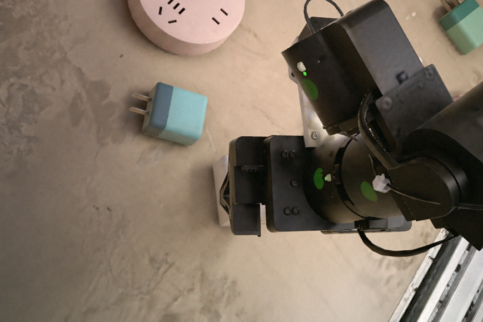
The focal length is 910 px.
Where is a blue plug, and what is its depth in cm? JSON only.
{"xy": [174, 119], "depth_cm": 75.6}
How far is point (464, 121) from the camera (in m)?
0.465
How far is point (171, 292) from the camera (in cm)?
73.8
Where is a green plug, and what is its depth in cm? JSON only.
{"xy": [469, 21], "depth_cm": 92.7}
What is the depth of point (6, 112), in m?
0.725
